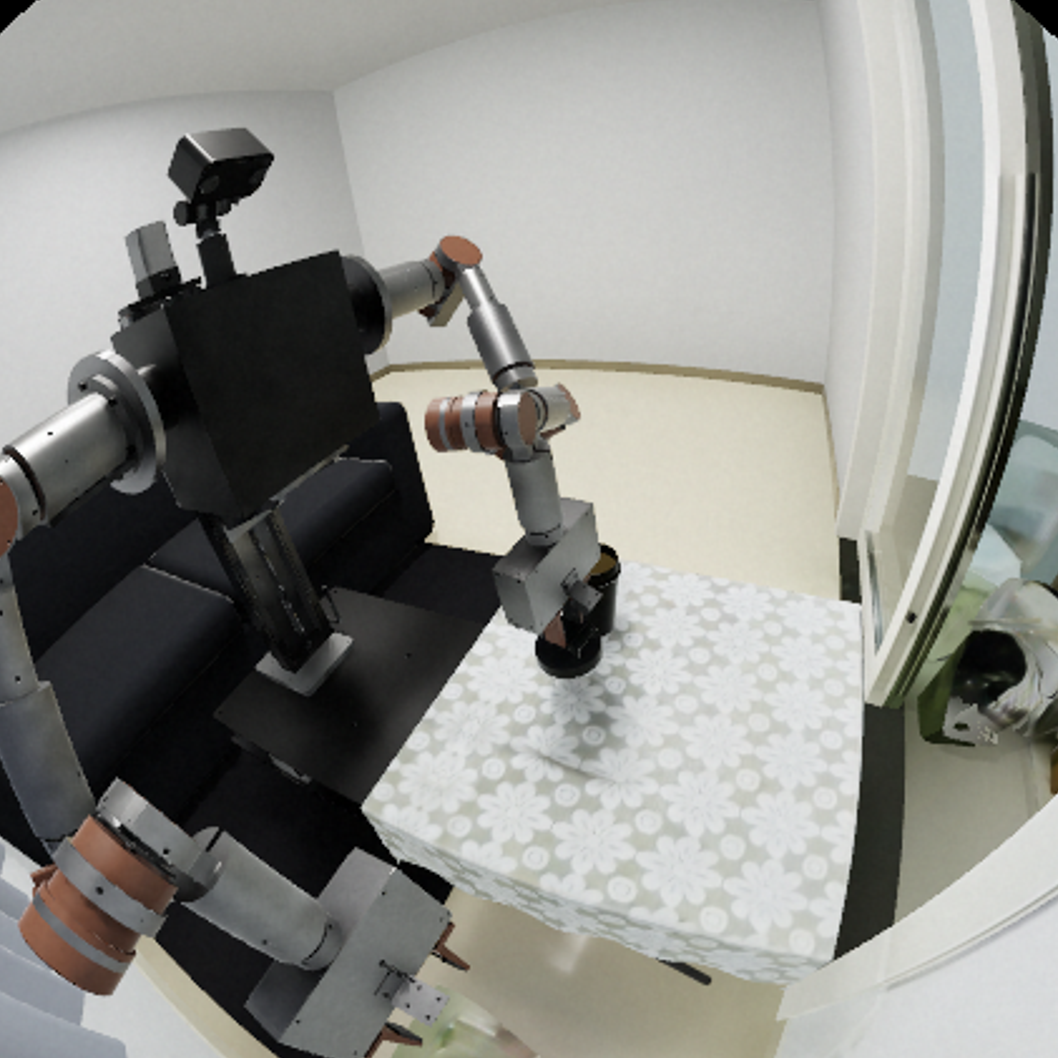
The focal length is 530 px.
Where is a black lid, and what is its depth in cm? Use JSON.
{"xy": [584, 637], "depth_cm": 66.7}
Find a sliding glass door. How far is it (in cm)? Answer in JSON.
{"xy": [973, 229], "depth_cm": 61.3}
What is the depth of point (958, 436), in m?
0.774
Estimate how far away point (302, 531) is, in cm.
145.3
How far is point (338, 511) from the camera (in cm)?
155.7
